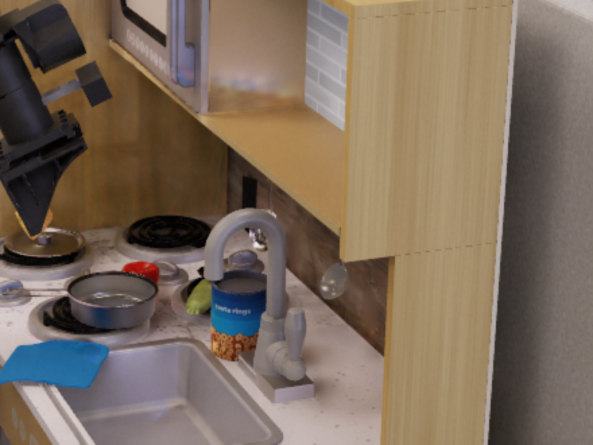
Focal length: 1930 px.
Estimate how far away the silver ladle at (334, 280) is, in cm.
198.2
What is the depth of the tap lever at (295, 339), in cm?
200.1
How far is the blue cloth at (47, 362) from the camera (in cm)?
203.3
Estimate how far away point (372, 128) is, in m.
1.70
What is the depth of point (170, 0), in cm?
202.7
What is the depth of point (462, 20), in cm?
170.0
